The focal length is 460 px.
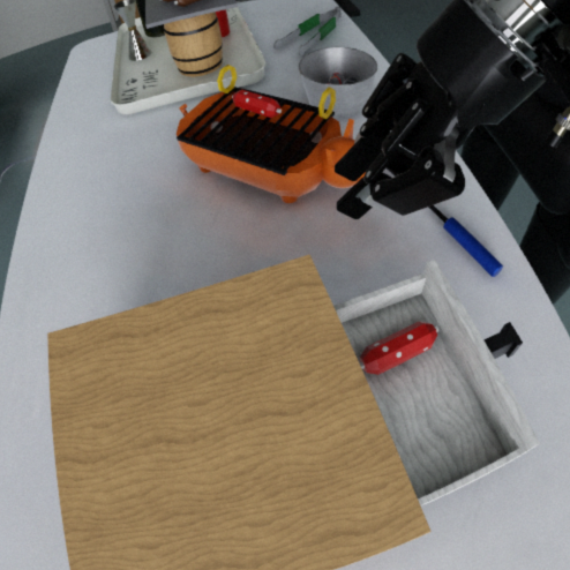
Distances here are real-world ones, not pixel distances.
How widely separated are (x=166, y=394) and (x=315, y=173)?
0.299m

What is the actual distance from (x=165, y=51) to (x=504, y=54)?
73.6cm

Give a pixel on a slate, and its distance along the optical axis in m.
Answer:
[160, 8], 0.602 m

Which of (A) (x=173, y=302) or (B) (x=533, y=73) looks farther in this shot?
(A) (x=173, y=302)

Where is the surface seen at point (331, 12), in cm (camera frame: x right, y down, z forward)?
(10.0, -52.9, 78.2)

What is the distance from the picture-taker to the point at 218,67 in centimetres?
70.7

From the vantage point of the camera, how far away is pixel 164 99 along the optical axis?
2.158 ft

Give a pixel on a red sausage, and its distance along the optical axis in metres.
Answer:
[410, 340], 0.339 metres

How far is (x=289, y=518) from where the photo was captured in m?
0.228

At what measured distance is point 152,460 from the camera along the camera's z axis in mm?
250

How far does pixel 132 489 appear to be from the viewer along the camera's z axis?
240mm

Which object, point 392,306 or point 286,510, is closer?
point 286,510

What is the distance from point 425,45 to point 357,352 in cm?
23.2

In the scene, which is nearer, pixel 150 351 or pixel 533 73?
pixel 533 73

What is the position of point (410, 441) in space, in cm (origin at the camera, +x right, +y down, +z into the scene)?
(9.3, 11.6, 31.8)

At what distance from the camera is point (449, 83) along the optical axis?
23.0 centimetres

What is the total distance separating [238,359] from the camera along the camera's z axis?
284mm

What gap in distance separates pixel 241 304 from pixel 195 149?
0.278 meters

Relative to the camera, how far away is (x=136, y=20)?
2.779ft
